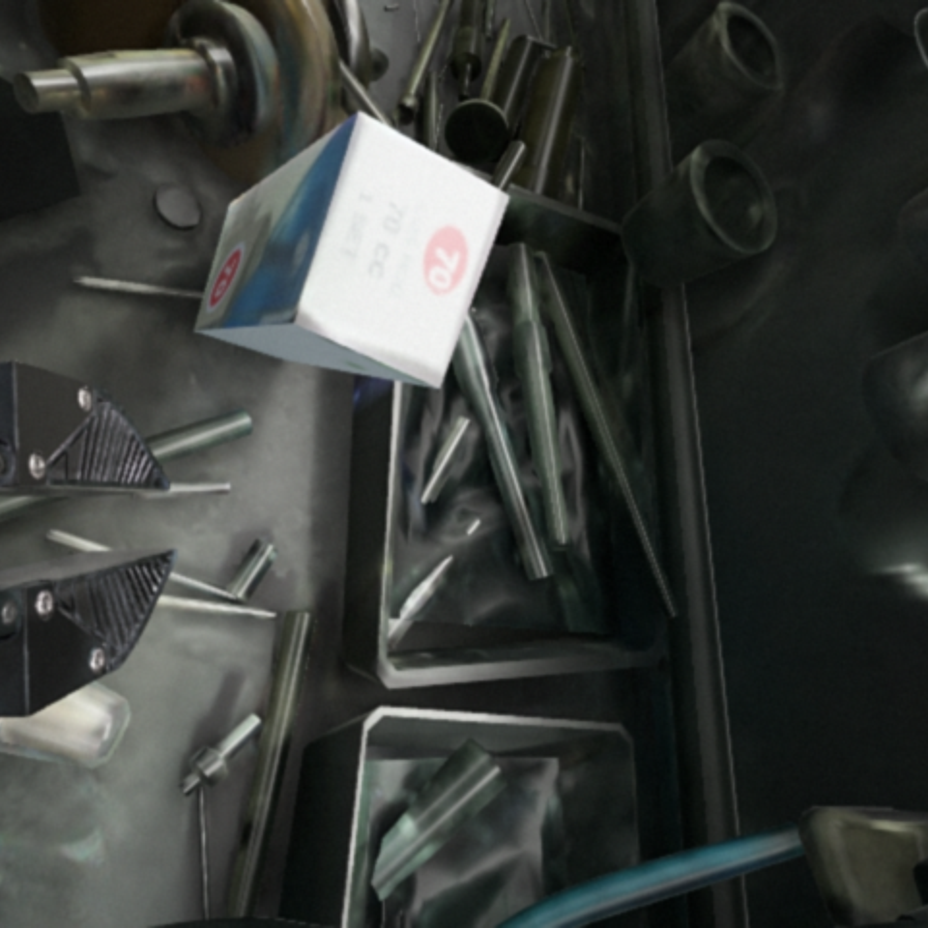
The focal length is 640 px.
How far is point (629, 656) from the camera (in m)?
0.273
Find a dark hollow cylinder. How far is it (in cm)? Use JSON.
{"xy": [681, 221], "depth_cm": 29.6}
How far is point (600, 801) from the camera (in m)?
0.245
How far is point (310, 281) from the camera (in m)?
0.156
